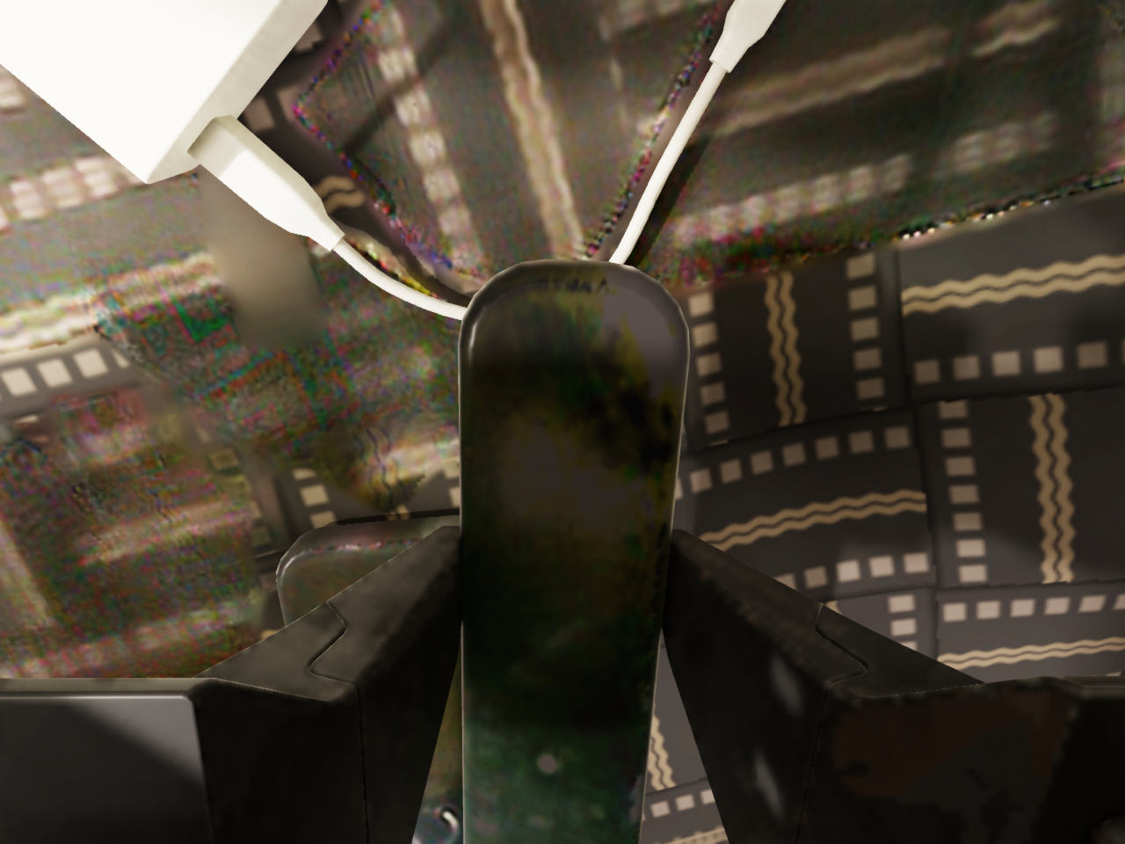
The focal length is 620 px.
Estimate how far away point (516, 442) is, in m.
0.090
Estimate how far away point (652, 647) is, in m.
0.101
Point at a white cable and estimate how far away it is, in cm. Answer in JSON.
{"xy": [279, 203], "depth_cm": 12.5}
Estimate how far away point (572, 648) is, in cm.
10.1
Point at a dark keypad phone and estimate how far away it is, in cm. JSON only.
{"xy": [581, 400], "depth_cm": 8.8}
